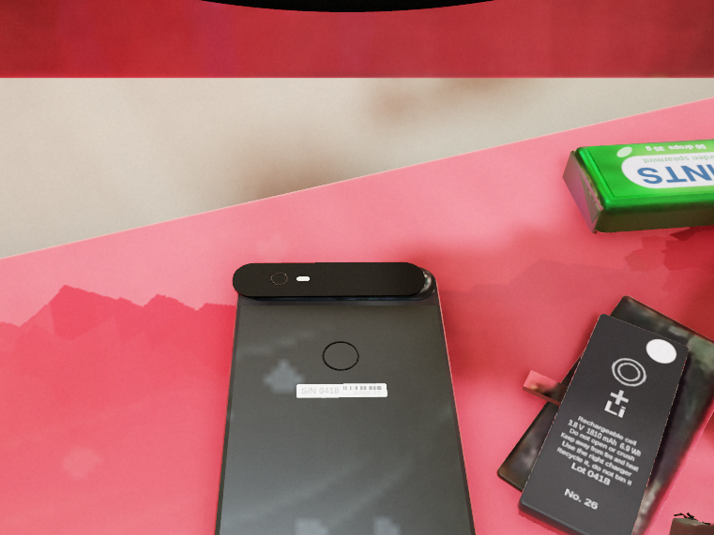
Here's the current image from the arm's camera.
The z-distance from the camera to the spot at pixel [596, 439] is 9.4 inches.
The spot at pixel [610, 210] is at a depth of 12.2 inches.
From the viewpoint of this photo, the spot at pixel [515, 138] is 15.4 inches away.
Of the black phone battery located at [625, 362] and the spot at pixel [386, 492], the shallower in depth is the spot at pixel [386, 492].
Between the dark grey phone located at [356, 533] and the spot at pixel [156, 152], the object deeper in the scene is the spot at pixel [156, 152].
Taking depth into account, the dark grey phone located at [356, 533] and the black phone battery located at [625, 362] are 4.5 inches apart.
